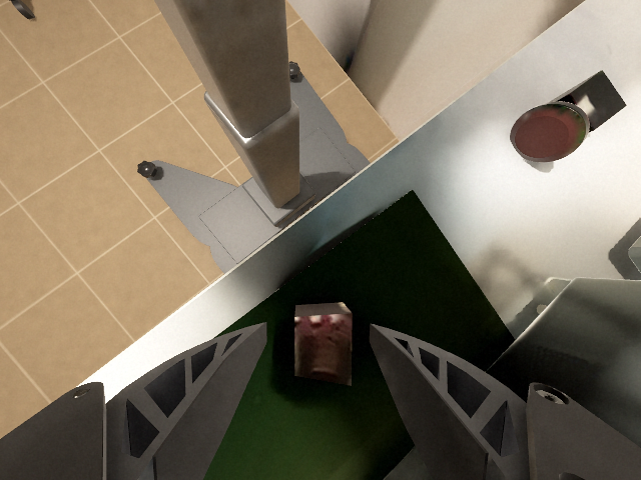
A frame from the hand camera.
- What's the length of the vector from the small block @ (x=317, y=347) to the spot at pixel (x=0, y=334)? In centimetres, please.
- About 148.6 cm.
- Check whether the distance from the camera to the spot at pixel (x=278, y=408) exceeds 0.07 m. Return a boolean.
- true
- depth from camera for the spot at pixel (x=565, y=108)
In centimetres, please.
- 12.3 cm, roughly.
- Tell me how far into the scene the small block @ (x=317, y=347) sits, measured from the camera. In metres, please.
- Roughly 0.107 m.
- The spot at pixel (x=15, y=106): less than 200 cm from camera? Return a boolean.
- true
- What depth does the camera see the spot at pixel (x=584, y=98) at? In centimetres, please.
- It's roughly 13.0 cm from the lens.
